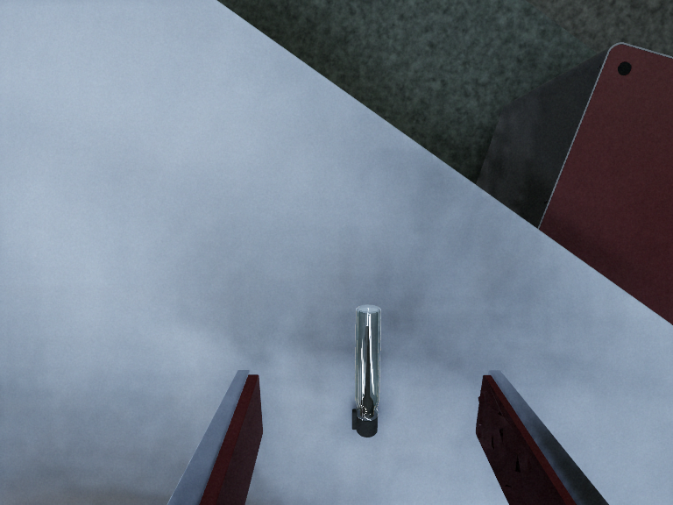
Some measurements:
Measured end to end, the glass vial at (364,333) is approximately 0.05 metres.
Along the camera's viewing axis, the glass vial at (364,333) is 0.12 metres out.
